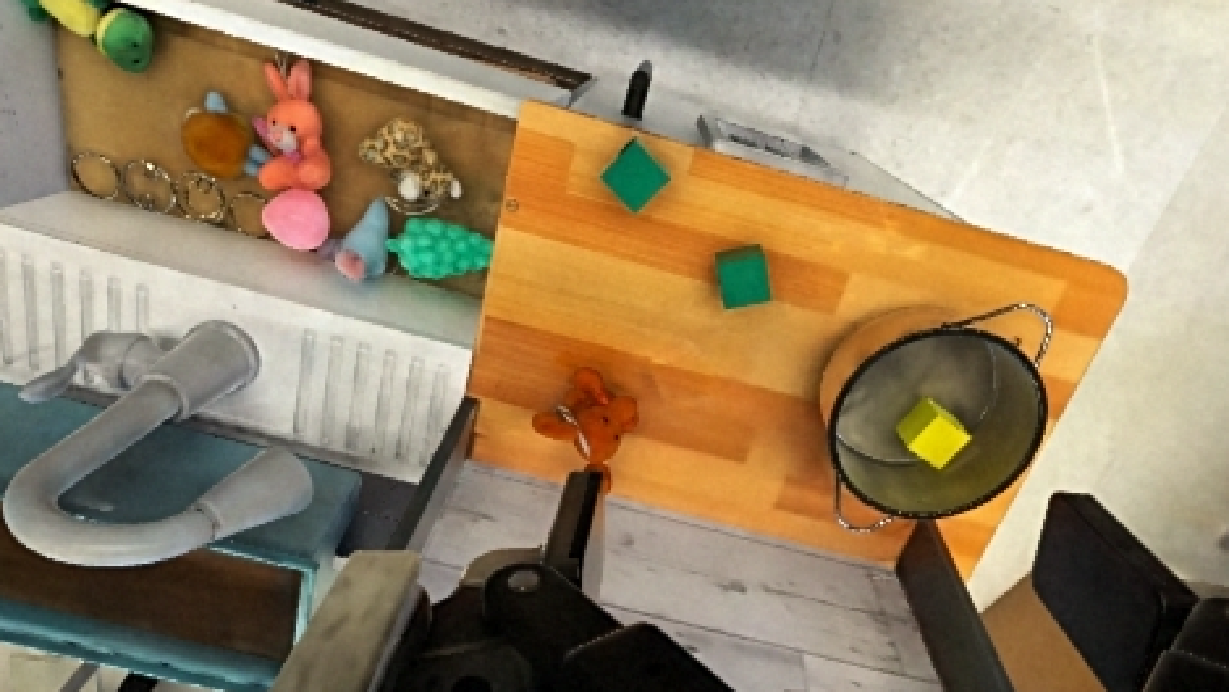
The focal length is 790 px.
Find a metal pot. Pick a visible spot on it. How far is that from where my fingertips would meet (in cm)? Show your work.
Where the fingertips would meet: at (813, 490), depth ≈ 16.7 cm
Metal pot: at (910, 339), depth ≈ 44.9 cm
Forward = object depth - fingertip depth = 44.9 - 16.7 = 28.2 cm
Right of the fingertips ≈ 11.9 cm
Down from the fingertips ≈ -5.9 cm
Straight-line distance = √(forward² + right² + down²) = √(28.2² + 11.9² + (-5.9)²) = 31.2 cm
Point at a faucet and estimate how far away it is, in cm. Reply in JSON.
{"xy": [286, 483], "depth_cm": 40.9}
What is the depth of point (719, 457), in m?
0.56
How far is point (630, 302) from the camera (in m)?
0.51
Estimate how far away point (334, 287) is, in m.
0.56
